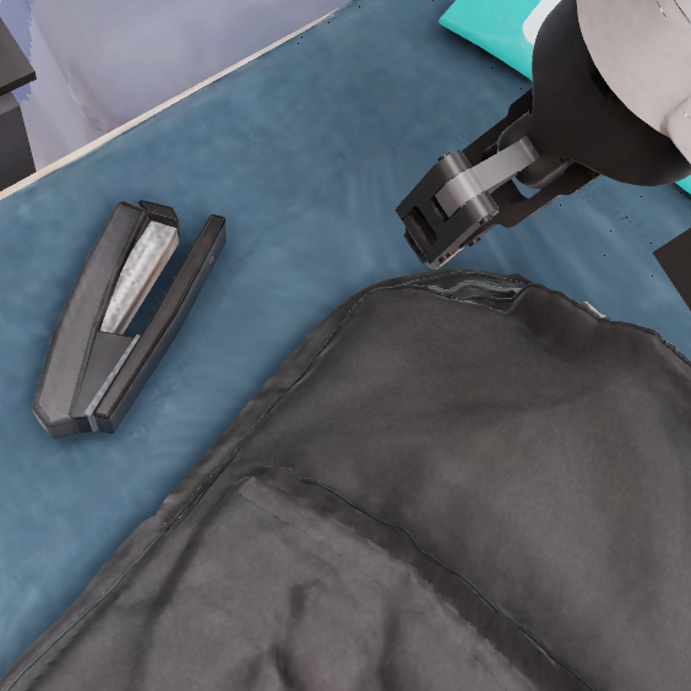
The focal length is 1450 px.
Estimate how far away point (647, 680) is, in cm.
63.4
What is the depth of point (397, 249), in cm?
77.9
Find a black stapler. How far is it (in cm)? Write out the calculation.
Position in the image: (81, 360)
Opposite edges: (57, 439), (175, 213)
Apparent size = √((175 − 57)² + (439 − 213)²) = 255 px
Actual size ≈ 12.6 cm
Depth = focal length × actual size ÷ apparent size = 1450 × 12.6 ÷ 255 = 71.6 cm
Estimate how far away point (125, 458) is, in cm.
71.1
